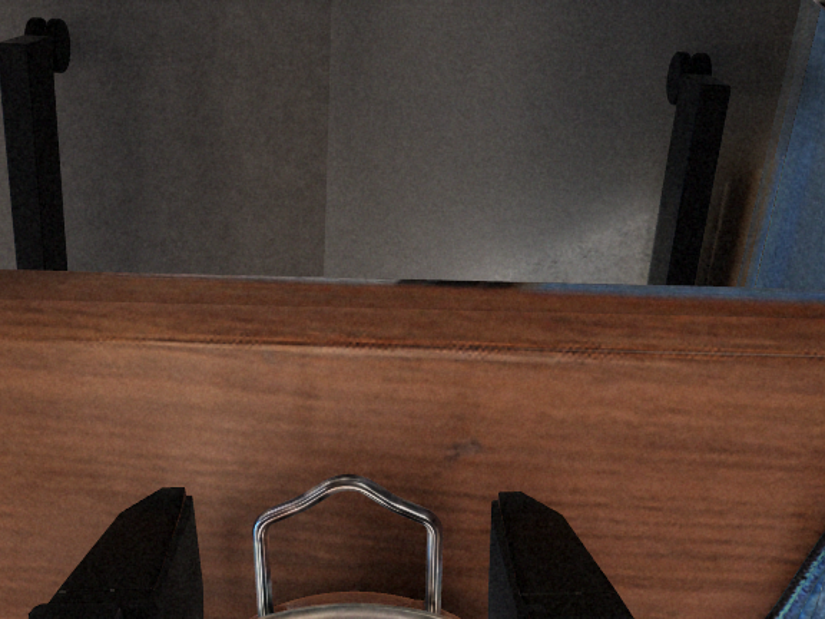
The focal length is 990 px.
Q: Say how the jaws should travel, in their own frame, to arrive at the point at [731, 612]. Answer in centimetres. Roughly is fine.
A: 8cm right; 4cm down; 3cm forward
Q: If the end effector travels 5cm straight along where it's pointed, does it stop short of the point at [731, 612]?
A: no
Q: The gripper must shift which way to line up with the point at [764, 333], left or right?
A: right
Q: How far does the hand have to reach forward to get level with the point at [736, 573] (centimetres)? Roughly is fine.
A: 3cm
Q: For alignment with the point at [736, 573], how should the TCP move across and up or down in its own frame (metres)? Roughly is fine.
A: 0.08m right; 0.03m down
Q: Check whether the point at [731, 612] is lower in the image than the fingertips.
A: yes
